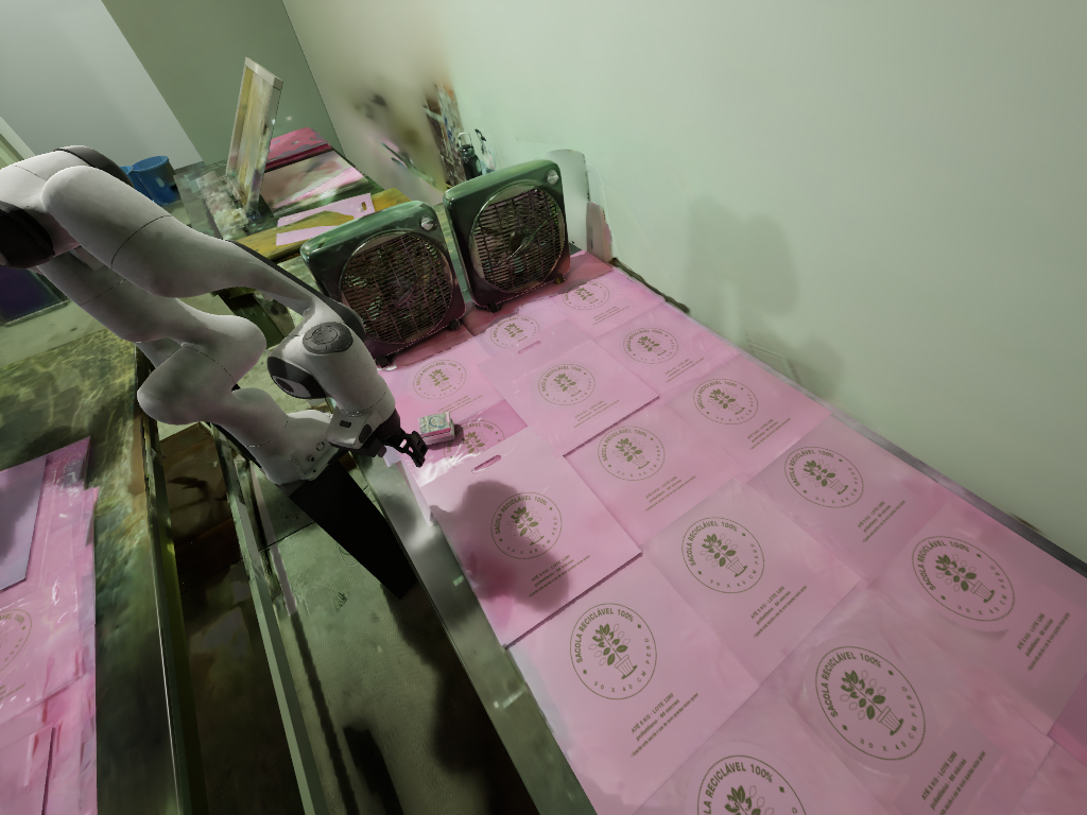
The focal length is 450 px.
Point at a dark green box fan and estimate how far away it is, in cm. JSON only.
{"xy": [500, 215], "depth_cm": 128.5}
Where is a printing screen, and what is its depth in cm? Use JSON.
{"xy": [258, 126], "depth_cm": 196.0}
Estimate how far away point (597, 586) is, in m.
0.875
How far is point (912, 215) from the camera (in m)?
0.777
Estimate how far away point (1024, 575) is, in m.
0.820
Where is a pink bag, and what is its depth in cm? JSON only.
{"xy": [512, 560], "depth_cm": 91.9}
